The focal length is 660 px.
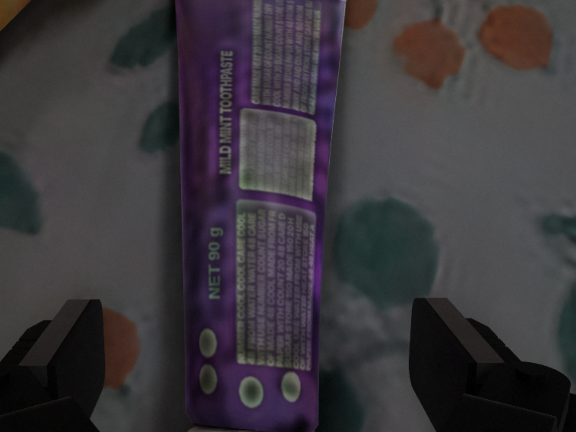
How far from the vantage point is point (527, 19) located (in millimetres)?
201

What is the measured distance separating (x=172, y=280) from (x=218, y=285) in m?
0.03

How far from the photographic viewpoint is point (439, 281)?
0.612ft

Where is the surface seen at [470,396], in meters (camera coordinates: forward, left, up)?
(0.094, -0.025, -0.025)

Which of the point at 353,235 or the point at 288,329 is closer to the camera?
the point at 288,329

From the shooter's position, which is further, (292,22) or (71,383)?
(292,22)

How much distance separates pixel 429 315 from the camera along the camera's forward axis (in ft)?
0.46

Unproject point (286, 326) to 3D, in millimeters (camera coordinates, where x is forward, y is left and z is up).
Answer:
(152, 0, -25)

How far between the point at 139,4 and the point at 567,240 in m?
0.14

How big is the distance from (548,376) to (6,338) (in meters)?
0.14

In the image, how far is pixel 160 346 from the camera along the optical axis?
0.18 m

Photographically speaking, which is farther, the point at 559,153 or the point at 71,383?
the point at 559,153

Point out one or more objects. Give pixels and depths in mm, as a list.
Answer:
- purple tube (264,357): 148 mm

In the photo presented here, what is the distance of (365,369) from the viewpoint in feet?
0.59

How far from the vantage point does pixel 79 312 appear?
137mm

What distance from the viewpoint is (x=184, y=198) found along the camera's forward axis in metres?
0.17

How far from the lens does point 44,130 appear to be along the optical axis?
0.18 meters
